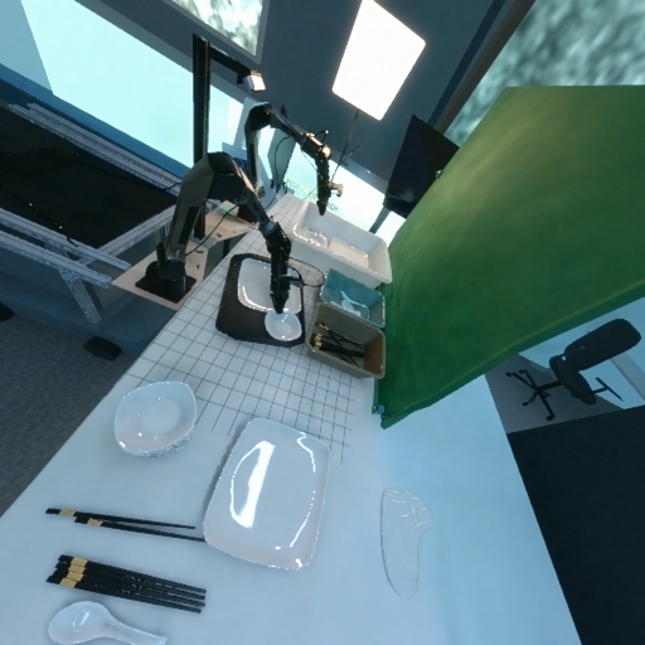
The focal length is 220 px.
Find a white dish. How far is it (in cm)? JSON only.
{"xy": [285, 326], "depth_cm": 80.5}
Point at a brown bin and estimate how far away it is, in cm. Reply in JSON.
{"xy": [350, 329], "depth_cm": 89.0}
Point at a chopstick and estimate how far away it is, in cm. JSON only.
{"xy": [100, 590], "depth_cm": 35.2}
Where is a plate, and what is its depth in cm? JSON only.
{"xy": [286, 485], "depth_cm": 50.4}
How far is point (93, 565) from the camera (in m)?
0.363
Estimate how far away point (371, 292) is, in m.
1.040
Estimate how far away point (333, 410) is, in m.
0.705
